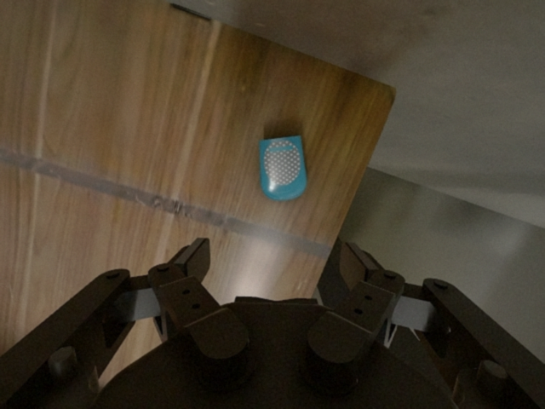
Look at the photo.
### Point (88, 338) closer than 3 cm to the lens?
No.

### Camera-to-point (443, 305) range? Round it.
Approximately 8 cm.

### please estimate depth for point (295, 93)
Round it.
It's about 26 cm away.

